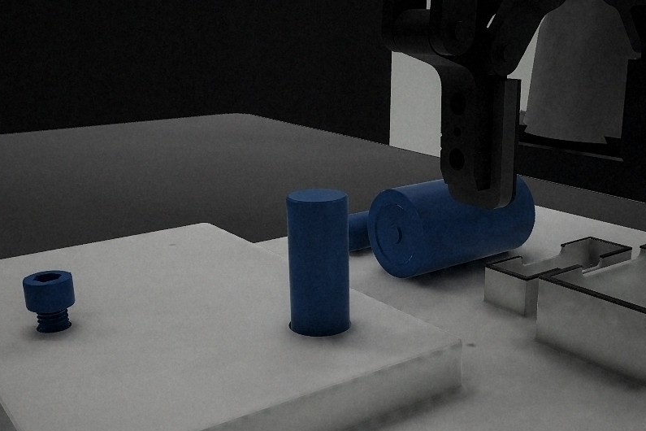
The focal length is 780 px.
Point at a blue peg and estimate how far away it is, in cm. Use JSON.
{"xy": [322, 258], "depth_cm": 19.8}
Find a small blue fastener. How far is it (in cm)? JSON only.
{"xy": [45, 293], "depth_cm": 20.5}
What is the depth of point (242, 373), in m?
0.18
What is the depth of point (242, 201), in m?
0.44
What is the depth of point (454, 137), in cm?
22.6
